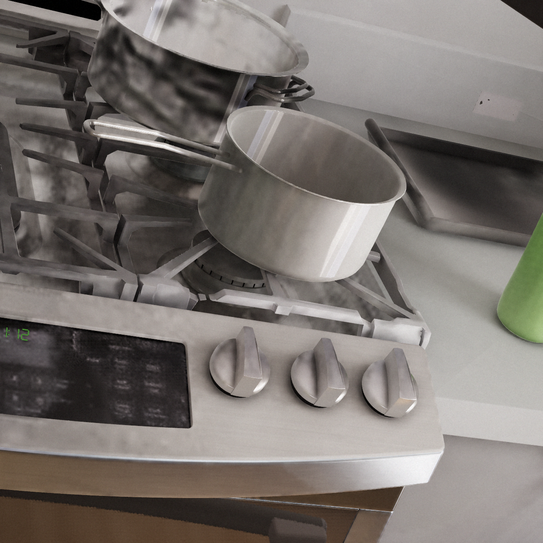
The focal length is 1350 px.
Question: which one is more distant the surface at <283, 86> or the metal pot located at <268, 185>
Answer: the surface at <283, 86>

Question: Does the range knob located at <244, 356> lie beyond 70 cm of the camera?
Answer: yep

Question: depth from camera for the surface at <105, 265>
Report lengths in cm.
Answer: 113.7 cm

